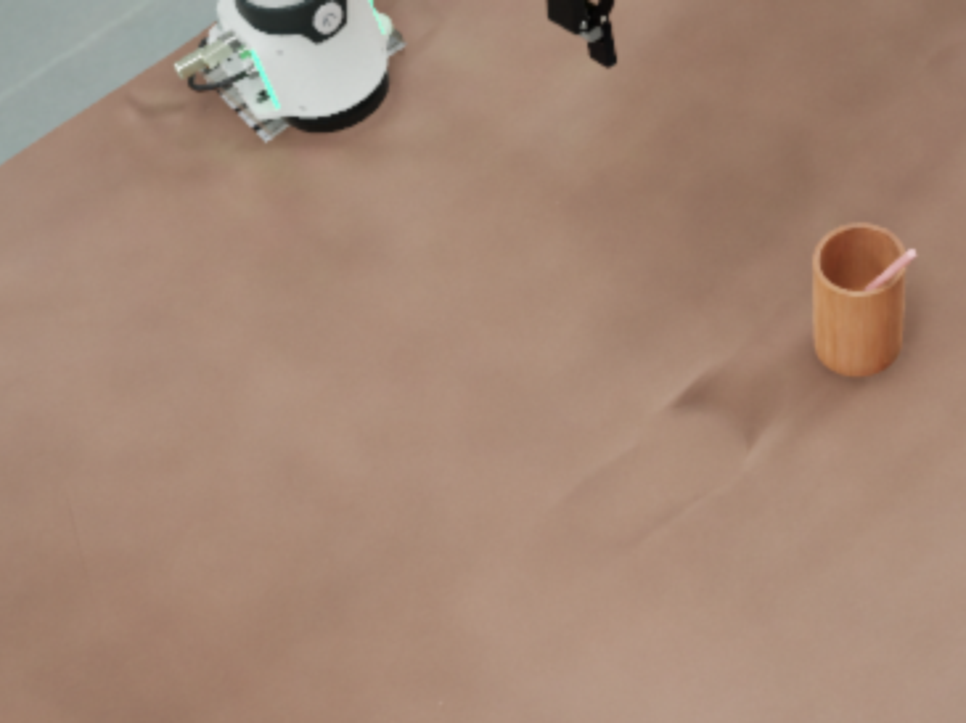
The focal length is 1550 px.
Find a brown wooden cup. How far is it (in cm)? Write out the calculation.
Position in the image: (840, 260)
Edge pixels: (858, 222), (858, 375)
Apparent span = 375 − 222 = 153 px
Physical span ≈ 14.3 cm
Distance = focal length × physical span ÷ apparent span = 1550 × 14.3 ÷ 153 = 144.9 cm
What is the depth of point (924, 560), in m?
1.333
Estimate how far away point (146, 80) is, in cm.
178.7
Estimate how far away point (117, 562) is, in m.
1.458
